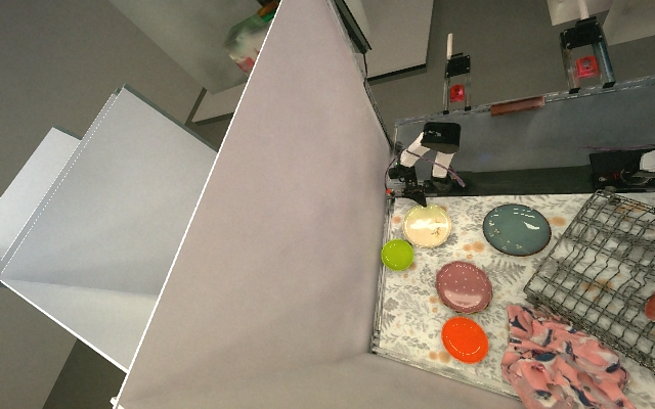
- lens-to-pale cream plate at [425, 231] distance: 44.3 inches.
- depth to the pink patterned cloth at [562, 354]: 28.3 inches.
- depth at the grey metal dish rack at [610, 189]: 32.5 inches.
